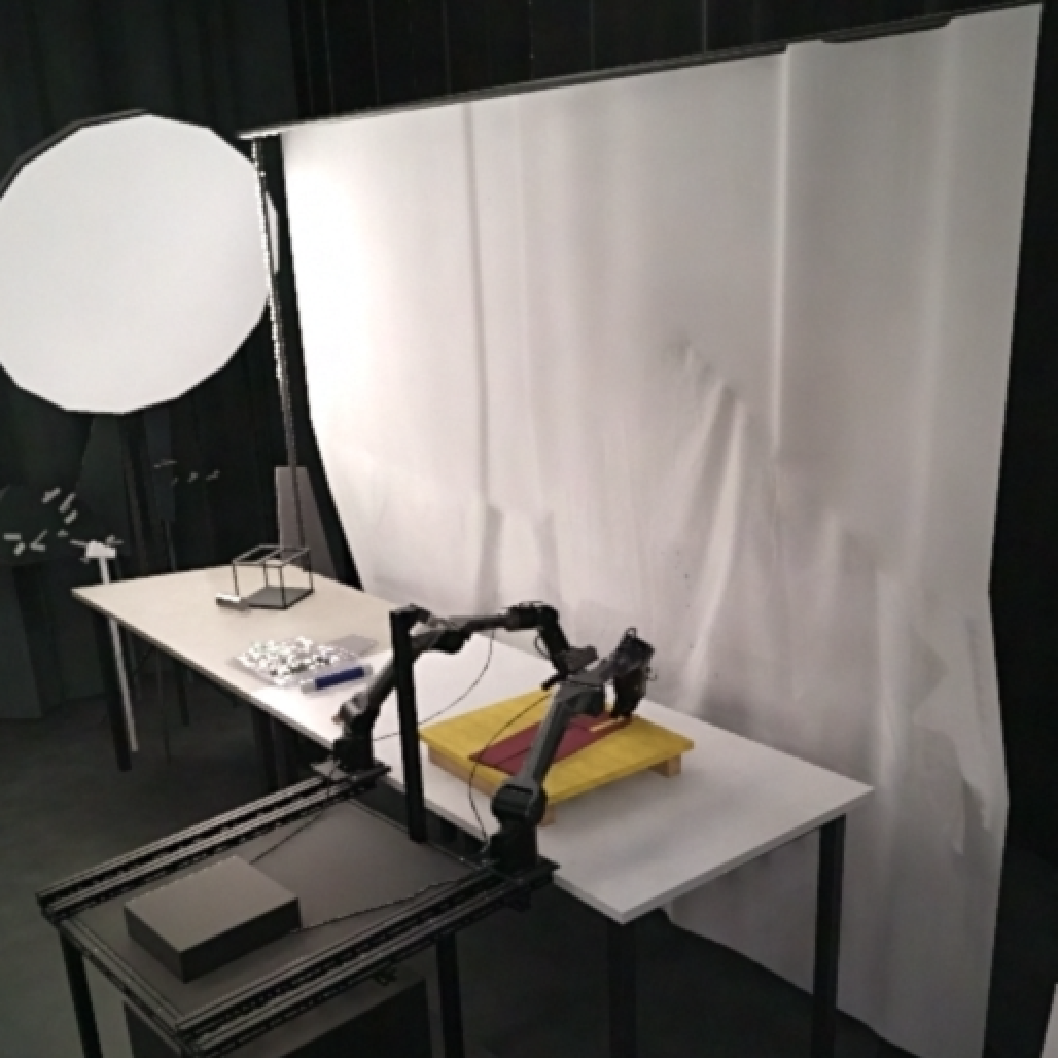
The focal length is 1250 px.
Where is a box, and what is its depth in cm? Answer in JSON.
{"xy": [239, 908], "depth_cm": 236.5}
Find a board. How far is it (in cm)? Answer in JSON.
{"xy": [667, 744], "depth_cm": 281.4}
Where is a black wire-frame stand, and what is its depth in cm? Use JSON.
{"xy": [270, 602], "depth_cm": 426.3}
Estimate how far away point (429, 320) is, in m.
3.793
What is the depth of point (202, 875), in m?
2.492
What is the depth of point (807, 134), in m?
2.516
